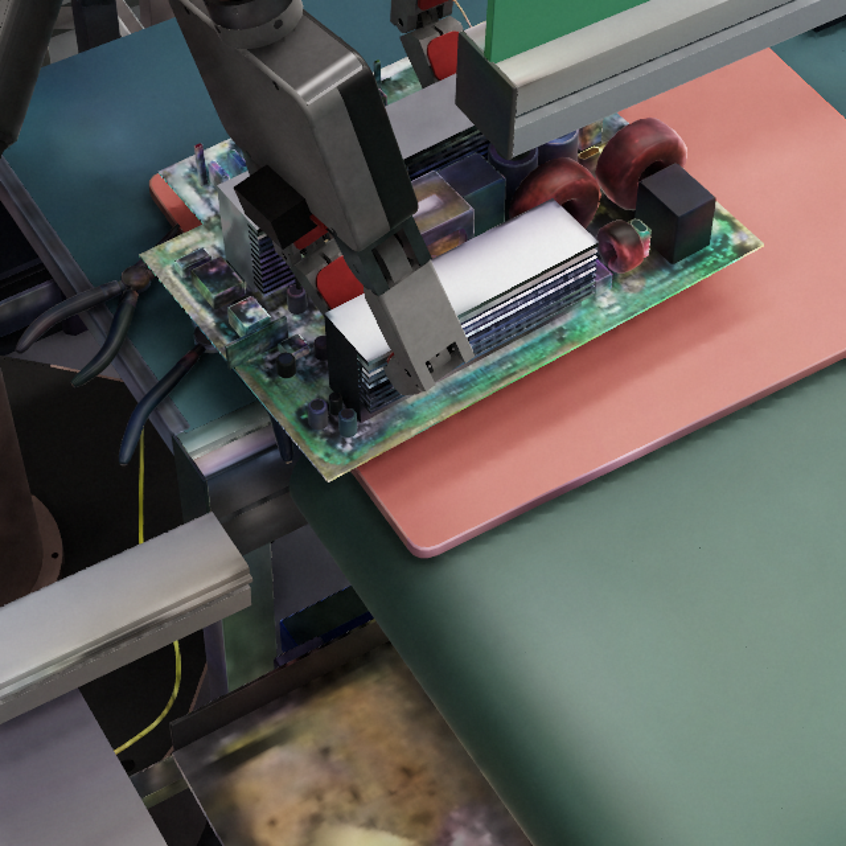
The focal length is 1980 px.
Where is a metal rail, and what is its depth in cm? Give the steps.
Position in the image: (70, 636)
Edges: (87, 567), (132, 660)
Span in the image = √((132 − 87)² + (660 − 567)²) = 103 px
Physical span ≈ 6.3 cm
Depth = focal length × physical span / span in the image = 1980 × 6.3 / 103 = 121.1 cm
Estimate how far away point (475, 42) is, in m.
0.77
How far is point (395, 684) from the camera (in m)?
1.45
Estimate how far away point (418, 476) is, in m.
1.25
